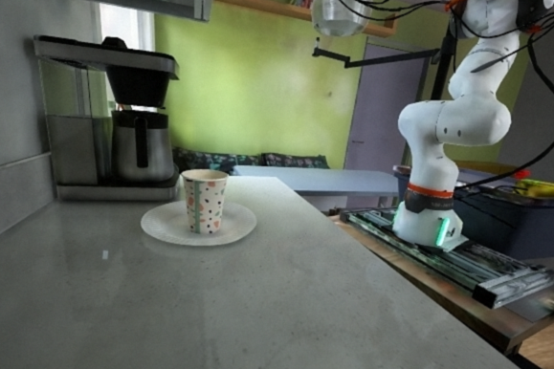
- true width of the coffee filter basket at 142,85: 8.3 cm
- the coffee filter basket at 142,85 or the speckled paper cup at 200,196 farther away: the coffee filter basket
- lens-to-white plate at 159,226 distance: 49.9 cm
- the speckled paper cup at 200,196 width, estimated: 6.9 cm
